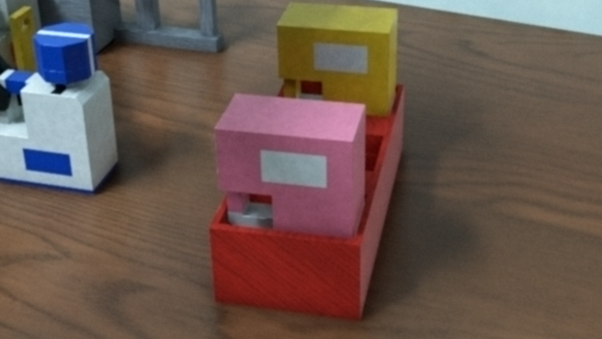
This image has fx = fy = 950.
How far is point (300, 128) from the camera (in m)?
0.567
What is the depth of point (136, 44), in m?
0.986
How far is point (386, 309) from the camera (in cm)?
61.3
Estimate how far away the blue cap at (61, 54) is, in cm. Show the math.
Actual span ≈ 4.4 cm
Opposite edges: (35, 58), (95, 49)
Span in the image = √((95 - 35)² + (58 - 49)²) = 61 px
Distance from the camera = focal length · actual span / span in the image = 950 · 4.4 / 61 = 68.5 cm
